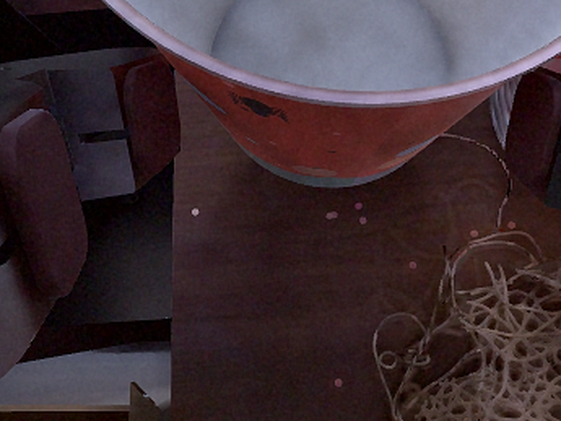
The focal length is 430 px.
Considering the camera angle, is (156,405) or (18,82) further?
(156,405)

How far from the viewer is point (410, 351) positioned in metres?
0.253

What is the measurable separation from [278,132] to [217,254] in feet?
0.541

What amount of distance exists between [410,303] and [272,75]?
159 mm

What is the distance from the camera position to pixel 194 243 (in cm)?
29.2

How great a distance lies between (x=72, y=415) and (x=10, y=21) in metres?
0.544

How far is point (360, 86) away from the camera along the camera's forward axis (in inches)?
8.99

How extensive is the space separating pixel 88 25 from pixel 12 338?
2.707ft

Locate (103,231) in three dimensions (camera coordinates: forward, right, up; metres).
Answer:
(0.686, -0.261, -0.032)

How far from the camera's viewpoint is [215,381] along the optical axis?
271mm

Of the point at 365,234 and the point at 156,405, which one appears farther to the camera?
the point at 156,405

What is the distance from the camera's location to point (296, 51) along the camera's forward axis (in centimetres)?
23.5

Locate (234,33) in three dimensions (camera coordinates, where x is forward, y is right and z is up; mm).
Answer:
(239, -23, 96)

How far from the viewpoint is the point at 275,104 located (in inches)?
4.37

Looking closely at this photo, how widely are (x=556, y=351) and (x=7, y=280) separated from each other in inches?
10.54

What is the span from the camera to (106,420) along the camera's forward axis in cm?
77.5

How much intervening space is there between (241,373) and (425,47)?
220 mm

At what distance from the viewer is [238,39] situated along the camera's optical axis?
0.238 m

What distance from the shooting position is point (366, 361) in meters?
0.259

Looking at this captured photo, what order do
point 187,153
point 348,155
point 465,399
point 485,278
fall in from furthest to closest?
point 187,153, point 485,278, point 465,399, point 348,155

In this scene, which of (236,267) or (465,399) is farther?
(236,267)

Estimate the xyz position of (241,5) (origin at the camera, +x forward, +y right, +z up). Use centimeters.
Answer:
(24.3, -2.0, 11.3)

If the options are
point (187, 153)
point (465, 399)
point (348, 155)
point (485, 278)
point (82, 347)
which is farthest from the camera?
point (82, 347)
